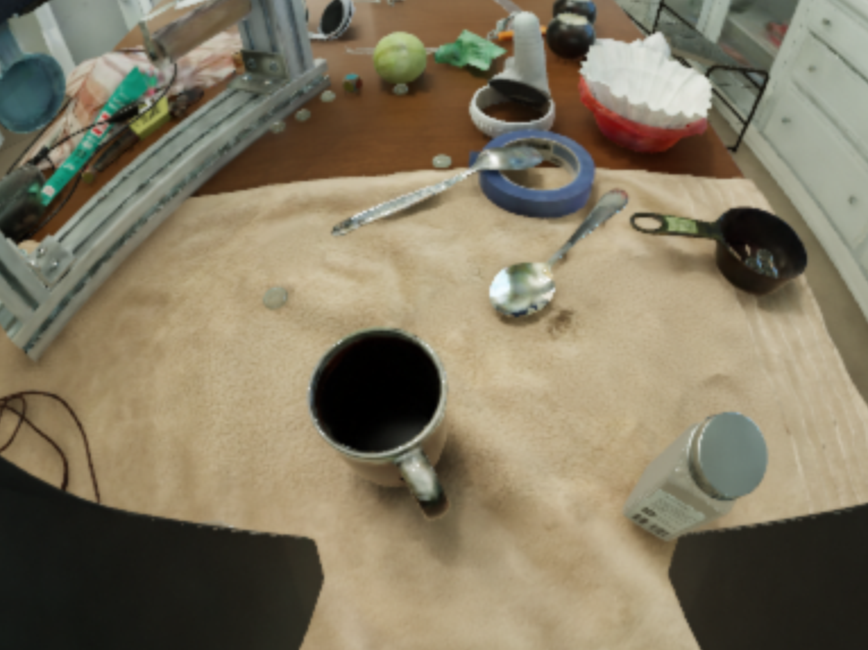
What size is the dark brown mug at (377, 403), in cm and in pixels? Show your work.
Real size ≈ 9.0 cm
Endpoints: (376, 326), (379, 484)
Size in the image = sqrt((379 - 376)^2 + (484 - 326)^2) = 158 px
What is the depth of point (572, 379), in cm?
35.0
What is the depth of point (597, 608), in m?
0.278
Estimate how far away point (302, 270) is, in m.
0.397
